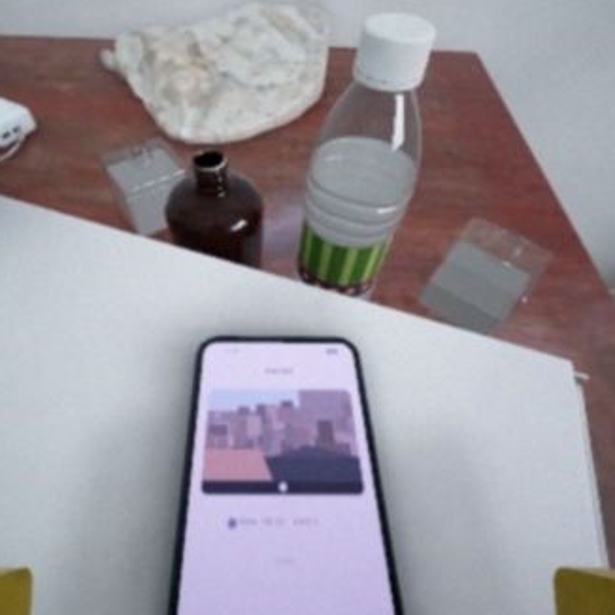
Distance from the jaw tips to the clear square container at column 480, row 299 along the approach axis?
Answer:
22.7 cm
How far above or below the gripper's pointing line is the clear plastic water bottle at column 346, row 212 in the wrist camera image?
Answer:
11.8 cm up
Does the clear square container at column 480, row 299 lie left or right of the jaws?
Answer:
Right
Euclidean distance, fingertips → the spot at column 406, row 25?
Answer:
21.1 cm
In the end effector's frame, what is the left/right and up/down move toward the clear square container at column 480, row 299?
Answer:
17.0 cm right, 7.6 cm up
